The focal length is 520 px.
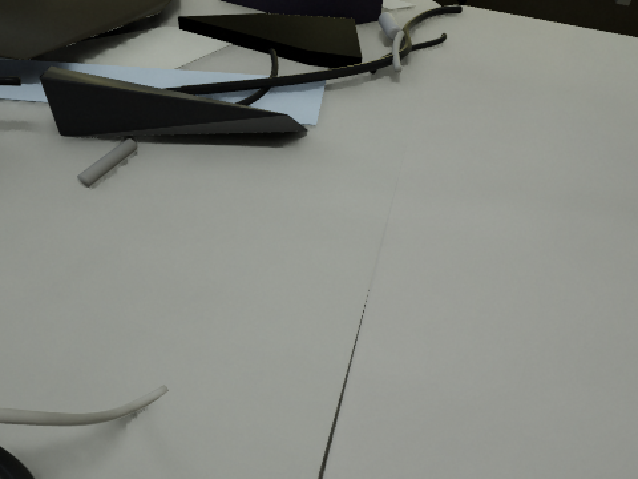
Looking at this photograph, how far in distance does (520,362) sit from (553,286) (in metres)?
0.05

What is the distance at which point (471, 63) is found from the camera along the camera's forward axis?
0.42 m

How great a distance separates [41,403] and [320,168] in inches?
7.13

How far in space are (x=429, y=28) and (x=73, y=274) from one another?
373 millimetres

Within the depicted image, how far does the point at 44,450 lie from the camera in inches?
7.12

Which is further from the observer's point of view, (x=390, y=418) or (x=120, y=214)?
(x=120, y=214)

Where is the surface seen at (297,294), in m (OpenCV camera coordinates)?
(-0.010, 0.025, 0.235)

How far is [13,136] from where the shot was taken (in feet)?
1.00

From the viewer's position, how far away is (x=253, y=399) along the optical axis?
198 millimetres

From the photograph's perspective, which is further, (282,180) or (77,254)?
(282,180)

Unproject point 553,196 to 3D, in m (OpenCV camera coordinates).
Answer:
(0.140, -0.026, 0.300)

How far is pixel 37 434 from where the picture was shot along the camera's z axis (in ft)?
0.61

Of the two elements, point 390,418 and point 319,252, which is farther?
point 319,252

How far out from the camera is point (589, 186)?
1.013 ft

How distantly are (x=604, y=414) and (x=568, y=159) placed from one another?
0.605 feet

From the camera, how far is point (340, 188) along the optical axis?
29.2 centimetres

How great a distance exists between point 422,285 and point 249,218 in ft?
0.31

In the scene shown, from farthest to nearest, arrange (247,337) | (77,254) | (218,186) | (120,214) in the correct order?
(218,186)
(120,214)
(77,254)
(247,337)

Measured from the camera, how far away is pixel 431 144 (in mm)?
330

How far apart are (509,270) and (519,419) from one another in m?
0.08

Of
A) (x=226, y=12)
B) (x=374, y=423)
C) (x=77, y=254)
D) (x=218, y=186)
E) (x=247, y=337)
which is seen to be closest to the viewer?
(x=374, y=423)

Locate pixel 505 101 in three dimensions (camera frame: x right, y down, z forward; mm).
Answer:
(139, -103, 378)

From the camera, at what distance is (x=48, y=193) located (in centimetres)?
27.3
